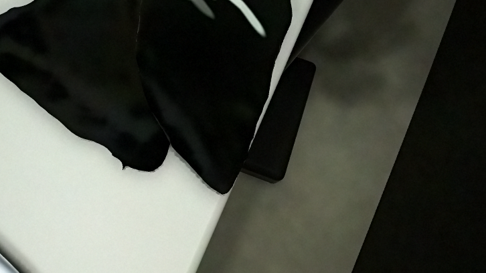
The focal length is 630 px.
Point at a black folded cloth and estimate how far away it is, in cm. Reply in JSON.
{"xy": [201, 3], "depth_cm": 32.7}
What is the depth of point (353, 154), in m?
1.243
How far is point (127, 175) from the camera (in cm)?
32.0
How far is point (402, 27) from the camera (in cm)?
135.1
